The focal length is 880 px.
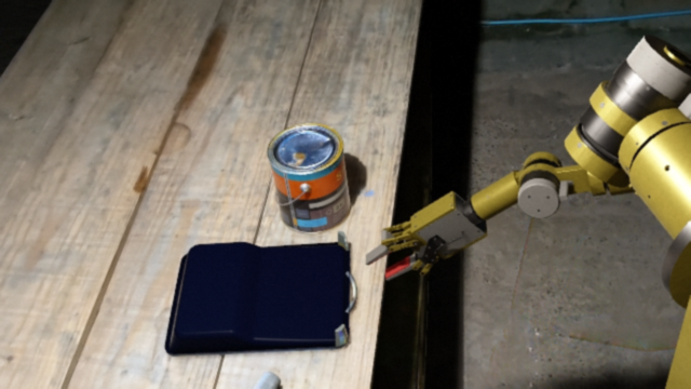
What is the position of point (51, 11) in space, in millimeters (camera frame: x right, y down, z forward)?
(-861, -536, 2581)

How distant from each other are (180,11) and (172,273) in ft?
3.26

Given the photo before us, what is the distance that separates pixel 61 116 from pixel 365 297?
3.236 feet

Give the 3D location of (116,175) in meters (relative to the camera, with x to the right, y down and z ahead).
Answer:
(-0.521, -0.043, 2.003)

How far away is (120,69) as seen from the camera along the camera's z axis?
2314 mm

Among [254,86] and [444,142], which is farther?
[444,142]

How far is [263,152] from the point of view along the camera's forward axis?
200.8 cm

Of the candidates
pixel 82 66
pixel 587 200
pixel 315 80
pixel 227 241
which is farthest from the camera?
pixel 587 200

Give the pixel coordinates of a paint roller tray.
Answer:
[216,298]

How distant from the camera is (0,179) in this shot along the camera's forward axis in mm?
2045

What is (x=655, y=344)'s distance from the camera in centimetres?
234.1

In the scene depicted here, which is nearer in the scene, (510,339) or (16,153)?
(16,153)

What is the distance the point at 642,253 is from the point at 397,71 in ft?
3.14

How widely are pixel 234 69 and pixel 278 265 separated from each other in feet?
2.32

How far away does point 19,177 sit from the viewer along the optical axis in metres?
2.04

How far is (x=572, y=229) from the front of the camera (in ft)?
8.71

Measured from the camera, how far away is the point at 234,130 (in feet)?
6.82

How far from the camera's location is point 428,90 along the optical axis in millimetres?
2553
